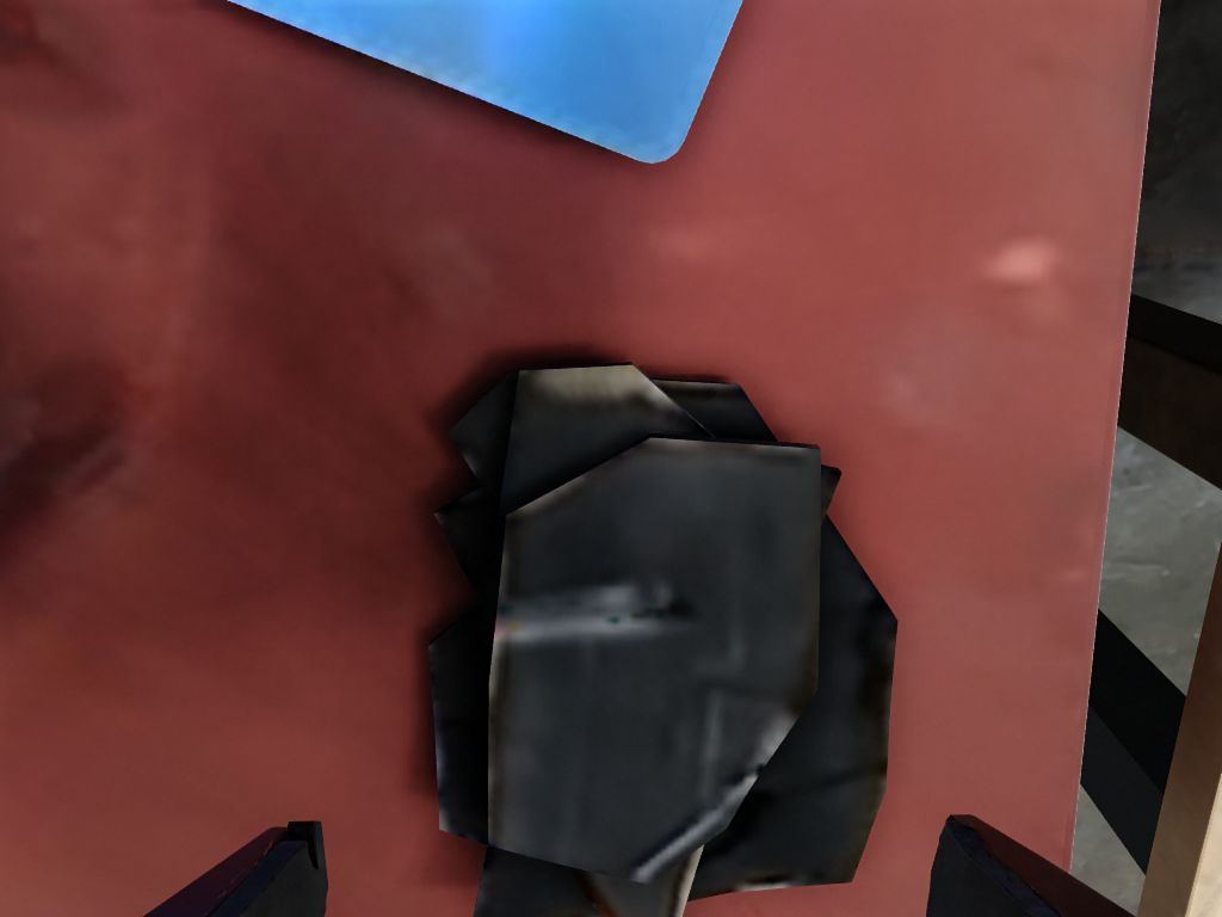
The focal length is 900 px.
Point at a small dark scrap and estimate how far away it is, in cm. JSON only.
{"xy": [631, 755], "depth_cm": 14.3}
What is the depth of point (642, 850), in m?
0.149
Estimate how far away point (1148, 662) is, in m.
0.550
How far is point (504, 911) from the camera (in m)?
0.158
